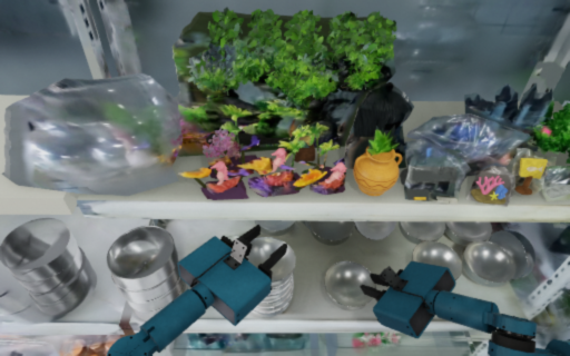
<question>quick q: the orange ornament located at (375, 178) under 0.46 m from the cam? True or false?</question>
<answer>false</answer>
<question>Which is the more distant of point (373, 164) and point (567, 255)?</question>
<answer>Point (567, 255) lies farther out.</answer>
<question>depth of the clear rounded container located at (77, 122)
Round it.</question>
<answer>That's 0.60 m.</answer>
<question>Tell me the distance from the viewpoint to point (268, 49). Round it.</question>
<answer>Point (268, 49) sits about 0.55 m away.</answer>
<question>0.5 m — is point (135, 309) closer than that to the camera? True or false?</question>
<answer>false</answer>
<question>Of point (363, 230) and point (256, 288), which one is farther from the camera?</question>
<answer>Point (363, 230) lies farther out.</answer>
